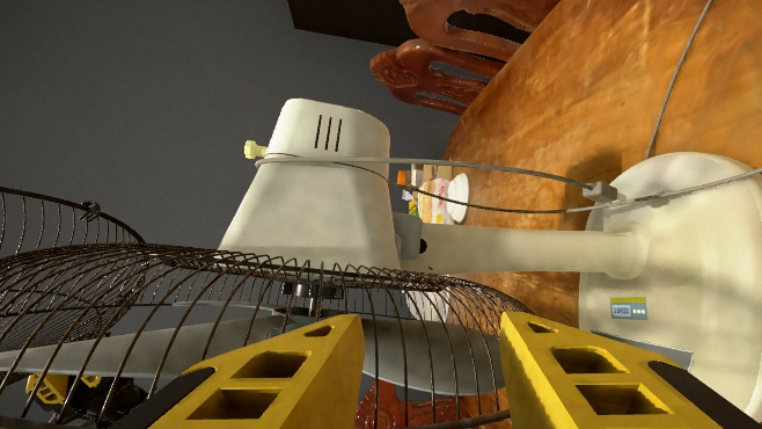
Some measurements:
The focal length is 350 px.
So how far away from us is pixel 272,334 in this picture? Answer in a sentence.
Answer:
The estimated depth of pixel 272,334 from the camera is 0.29 metres.
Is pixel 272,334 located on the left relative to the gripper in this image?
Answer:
Yes.
